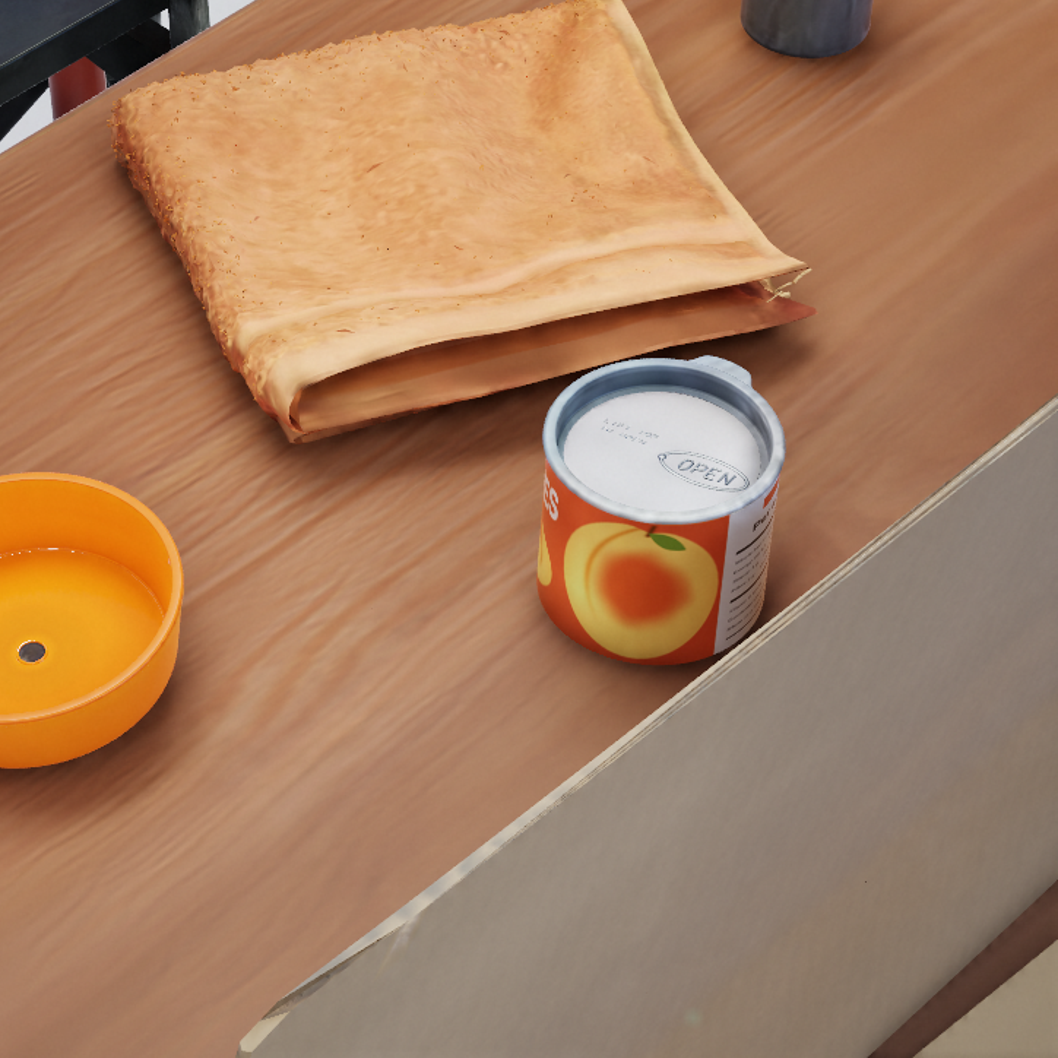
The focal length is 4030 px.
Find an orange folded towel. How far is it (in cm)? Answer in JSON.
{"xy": [330, 206], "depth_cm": 123.0}
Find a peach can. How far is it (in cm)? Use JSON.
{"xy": [729, 437], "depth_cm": 110.9}
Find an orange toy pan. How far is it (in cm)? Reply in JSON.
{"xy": [27, 630], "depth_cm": 111.5}
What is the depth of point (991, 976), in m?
1.196
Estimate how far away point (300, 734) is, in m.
1.096
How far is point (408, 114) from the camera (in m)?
1.252
